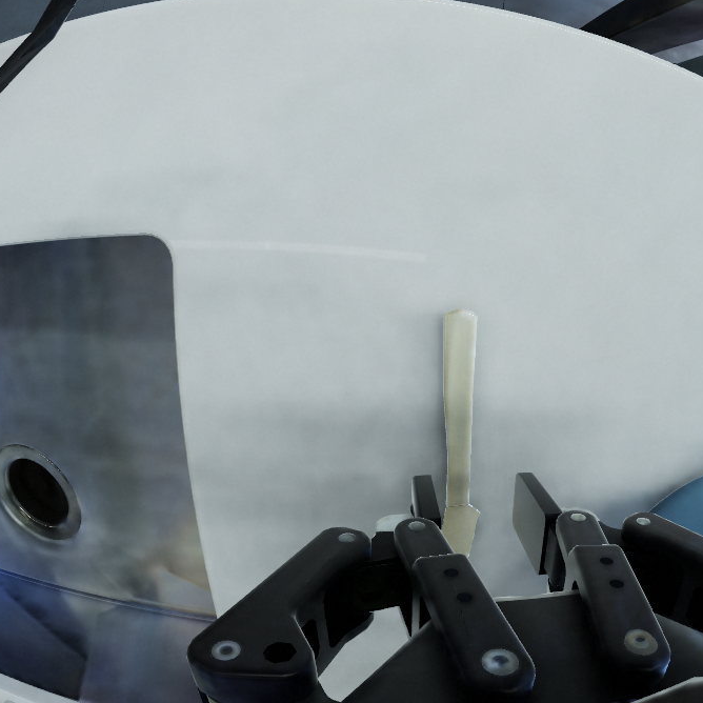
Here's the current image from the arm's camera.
Q1. Say whether the knife at (462, 538) is located less than 0.1 m from the camera that shot this. True or false?
A1. false

Q2. Tell me how far it is between the knife at (462, 538) and the surface at (626, 52).
A2. I'd say 0.208 m.

Q3. Check whether the distance from the camera to the surface at (626, 52) exceeds 0.08 m. True or false?
A3. true

Q4. At what distance from the camera does the surface at (115, 360) appear?
A4. Roughly 0.350 m from the viewpoint.

